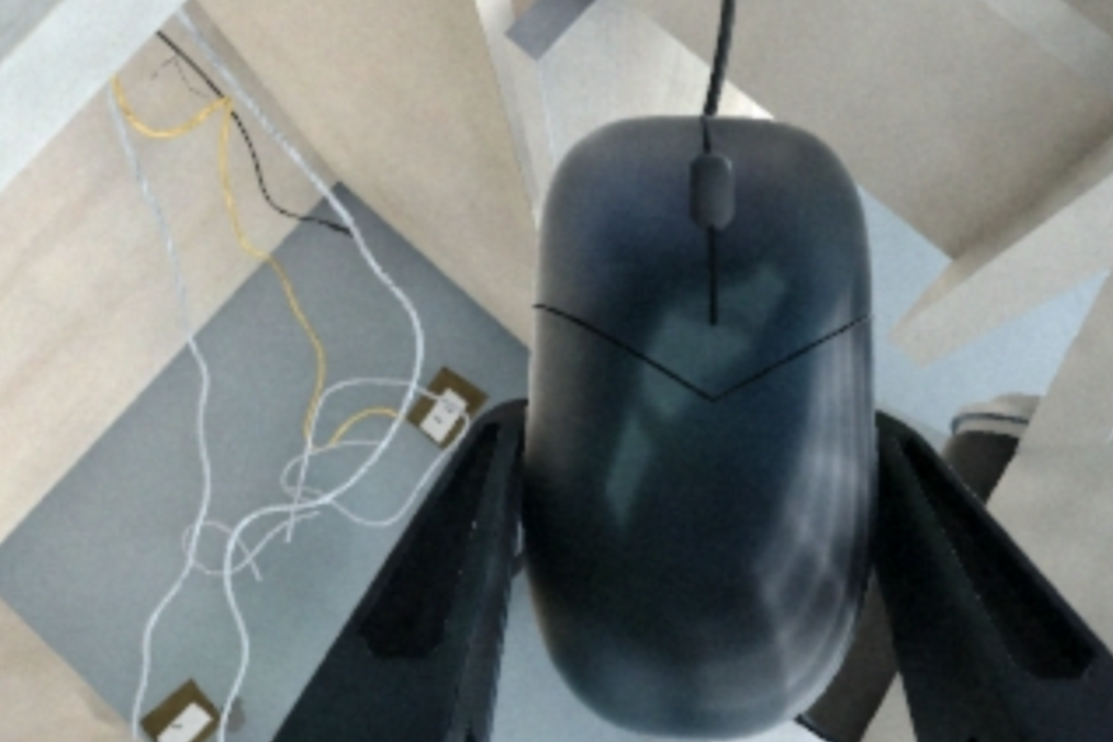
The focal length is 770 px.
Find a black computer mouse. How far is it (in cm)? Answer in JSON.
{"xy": [656, 523], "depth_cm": 9.9}
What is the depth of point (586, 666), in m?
0.107
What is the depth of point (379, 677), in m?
0.077
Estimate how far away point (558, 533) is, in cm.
10.4
